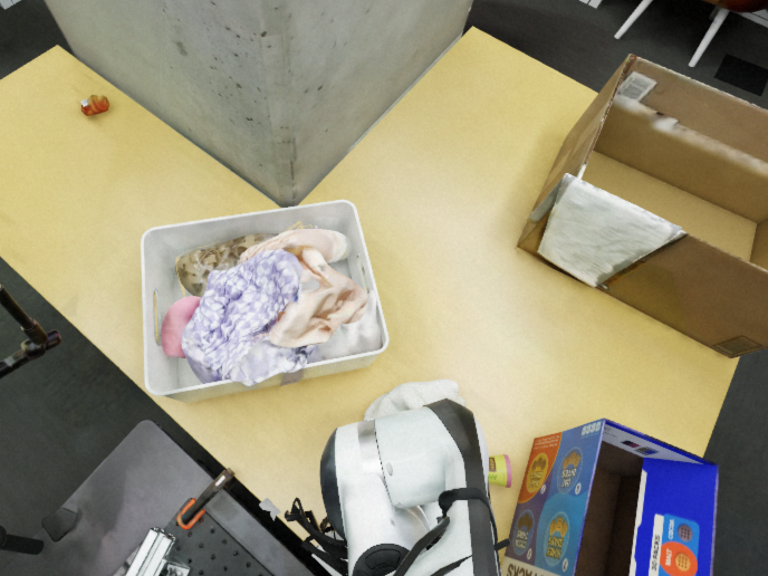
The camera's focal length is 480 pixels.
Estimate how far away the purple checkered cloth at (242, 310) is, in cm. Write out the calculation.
Real span ≈ 19.9 cm
Endpoints: (235, 265), (254, 384)
Span in the image = √((254 - 235)² + (384 - 265)²) = 121 px
Depth = focal length · real span / span in the image = 480 · 19.9 / 121 = 78.9 cm
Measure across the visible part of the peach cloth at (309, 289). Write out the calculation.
Real span ≈ 19.8 cm
Endpoints: (287, 231), (328, 340)
Span in the image = √((328 - 287)² + (340 - 231)²) = 116 px
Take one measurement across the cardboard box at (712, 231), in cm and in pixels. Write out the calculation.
Real span ≈ 45.2 cm
Endpoints: (673, 329), (763, 108)
Span in the image = √((763 - 673)² + (329 - 108)²) = 239 px
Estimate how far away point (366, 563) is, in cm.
44.4
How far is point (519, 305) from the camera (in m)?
0.983
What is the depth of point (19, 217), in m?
1.021
